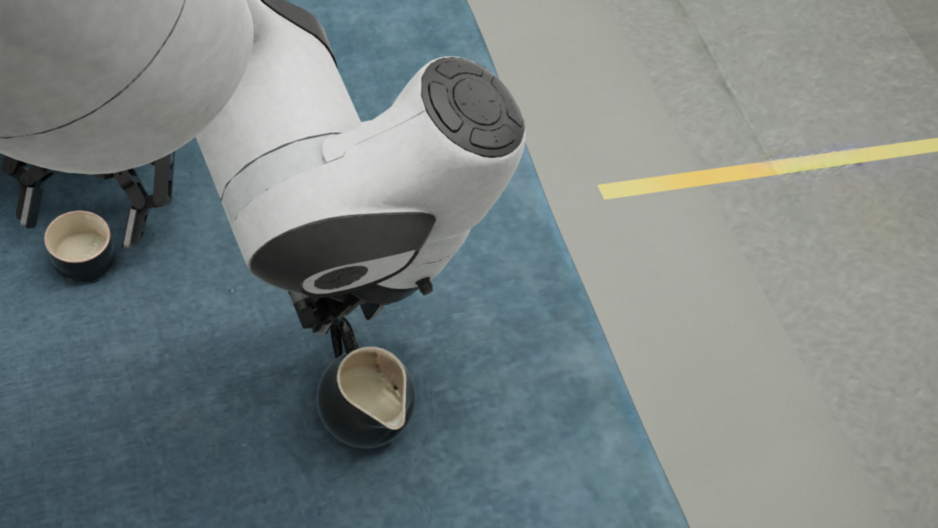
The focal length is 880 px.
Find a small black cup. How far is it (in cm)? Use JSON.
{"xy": [89, 251], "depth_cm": 84.6}
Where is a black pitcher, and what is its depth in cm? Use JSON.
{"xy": [370, 391], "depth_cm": 83.6}
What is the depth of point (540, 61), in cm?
215.7
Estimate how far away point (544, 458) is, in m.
0.843
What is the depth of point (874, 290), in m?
2.016
